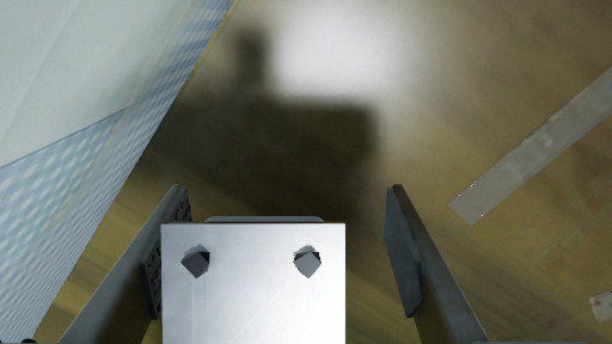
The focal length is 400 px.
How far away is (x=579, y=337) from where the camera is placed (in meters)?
0.35

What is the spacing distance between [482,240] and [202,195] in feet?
0.71

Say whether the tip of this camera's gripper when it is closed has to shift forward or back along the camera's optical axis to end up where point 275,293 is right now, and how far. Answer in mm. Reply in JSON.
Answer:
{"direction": "back", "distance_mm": 115}

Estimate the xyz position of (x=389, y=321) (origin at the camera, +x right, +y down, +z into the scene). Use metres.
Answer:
(0.071, 0.128, 0.342)

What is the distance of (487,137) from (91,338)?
0.27m

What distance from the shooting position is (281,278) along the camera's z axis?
2.33 inches

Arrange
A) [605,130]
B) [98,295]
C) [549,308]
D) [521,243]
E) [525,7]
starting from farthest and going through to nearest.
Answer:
[549,308]
[521,243]
[605,130]
[525,7]
[98,295]

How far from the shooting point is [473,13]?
0.25 meters

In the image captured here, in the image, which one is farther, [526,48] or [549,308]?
[549,308]

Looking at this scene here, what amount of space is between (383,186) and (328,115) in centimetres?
6.8

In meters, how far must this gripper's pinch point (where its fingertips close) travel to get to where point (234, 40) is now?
0.14

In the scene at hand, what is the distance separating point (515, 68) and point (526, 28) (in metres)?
0.03

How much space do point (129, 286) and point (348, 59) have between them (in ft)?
0.65

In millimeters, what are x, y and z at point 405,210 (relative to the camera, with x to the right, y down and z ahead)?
(37, 14, 150)

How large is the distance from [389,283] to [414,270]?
0.698ft

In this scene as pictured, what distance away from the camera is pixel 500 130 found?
0.28 metres

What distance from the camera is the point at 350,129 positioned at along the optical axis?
0.28 metres

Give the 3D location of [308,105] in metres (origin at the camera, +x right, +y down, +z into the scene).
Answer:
(0.002, -0.045, 0.275)

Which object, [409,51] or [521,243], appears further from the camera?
[521,243]

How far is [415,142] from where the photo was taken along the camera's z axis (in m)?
0.28

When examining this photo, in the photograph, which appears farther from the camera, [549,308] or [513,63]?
[549,308]

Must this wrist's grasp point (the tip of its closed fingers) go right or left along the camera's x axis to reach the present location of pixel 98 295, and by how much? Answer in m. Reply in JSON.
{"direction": "left", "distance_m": 0.049}

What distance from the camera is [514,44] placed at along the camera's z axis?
0.858 feet

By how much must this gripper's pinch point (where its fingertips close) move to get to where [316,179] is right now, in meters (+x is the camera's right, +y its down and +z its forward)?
(0.015, -0.011, 0.120)

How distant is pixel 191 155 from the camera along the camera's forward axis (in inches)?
11.29

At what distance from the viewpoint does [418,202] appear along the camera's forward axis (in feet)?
0.99

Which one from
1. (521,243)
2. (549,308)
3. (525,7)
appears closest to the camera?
(525,7)
